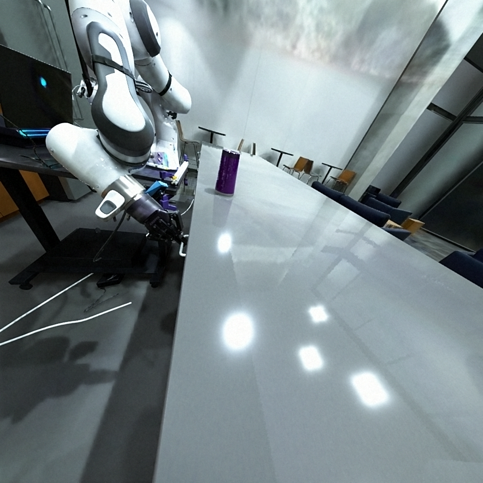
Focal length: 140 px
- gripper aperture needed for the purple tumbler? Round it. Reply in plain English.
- The purple tumbler has a width of 7 centimeters.
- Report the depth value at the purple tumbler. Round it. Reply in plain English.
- The distance from the camera to the purple tumbler comes out to 56 centimeters.
